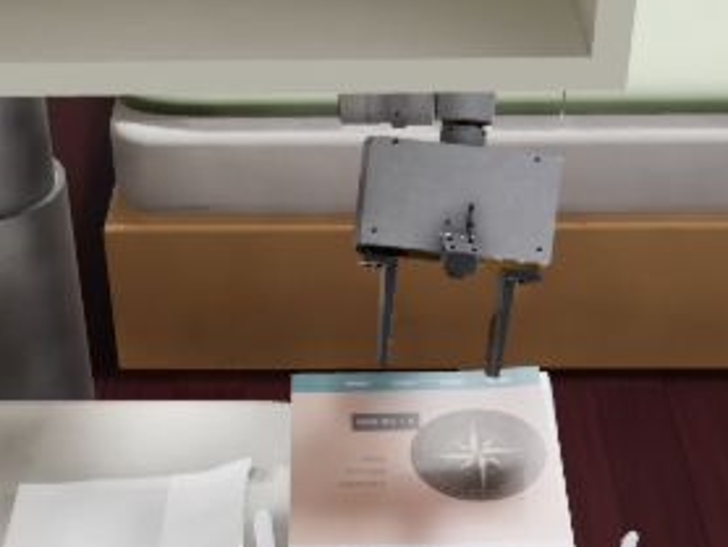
Tell me the distance from the viewpoint to the spot at pixel [27, 234].
around 1.52 metres
Tell me the distance from the viewpoint to the salmon pink workbook near [433, 461].
around 1.19 metres
Tell me the distance from the viewpoint to the spot at pixel [244, 153].
around 2.43 metres
Tell me the distance from the viewpoint to the spot at pixel [129, 147].
around 2.43 metres
Tell me the distance from the viewpoint to the spot at pixel [341, 278].
around 2.55 metres
Tell me the distance from the viewpoint to the spot at pixel [297, 158].
around 2.44 metres
Range to the spot at pixel [310, 192]?
around 2.47 metres
In this image, is the spot at pixel [318, 291] over 6 metres away from the camera? True or false?
false
